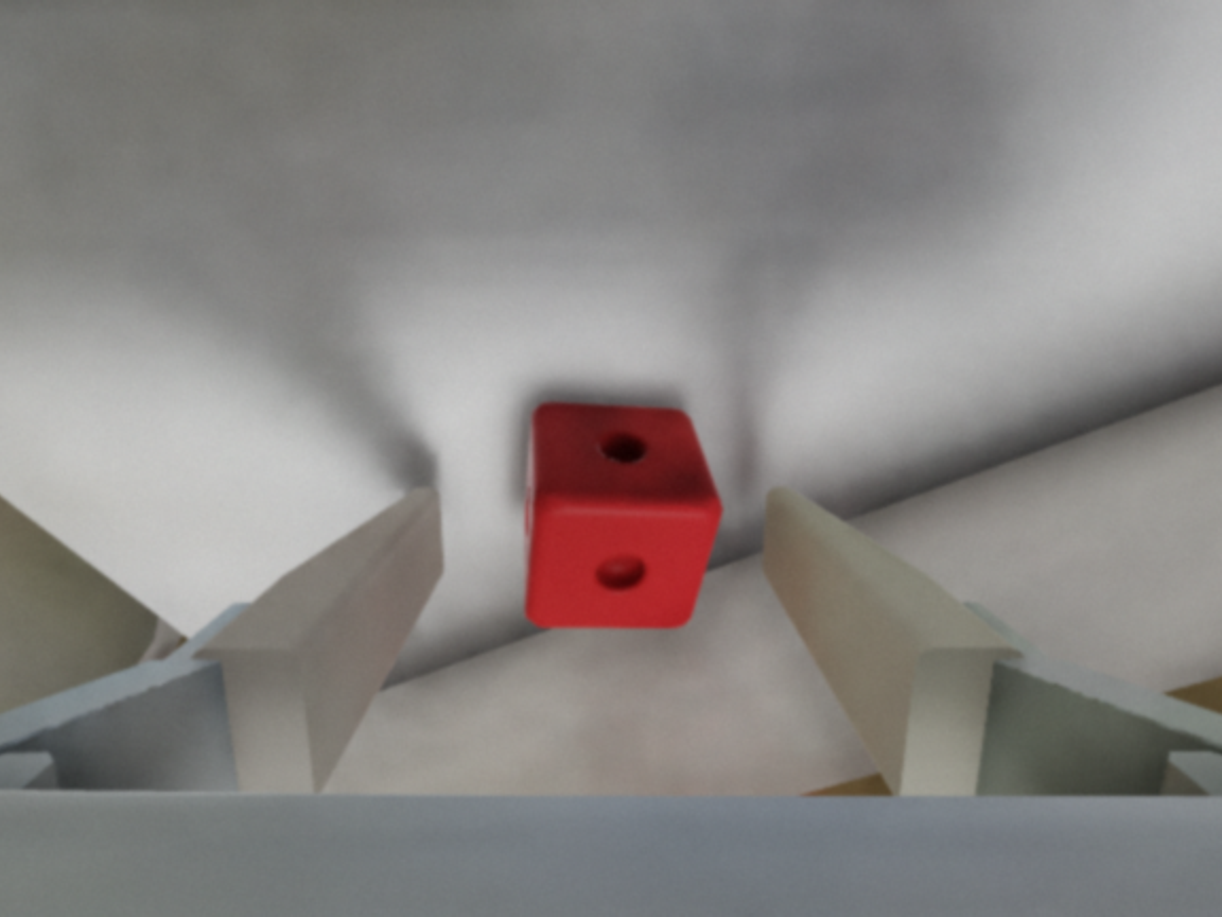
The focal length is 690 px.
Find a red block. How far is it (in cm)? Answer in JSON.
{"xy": [654, 487], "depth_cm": 11.9}
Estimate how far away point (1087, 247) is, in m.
0.131
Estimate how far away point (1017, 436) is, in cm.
15.7
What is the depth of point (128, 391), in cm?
13.2
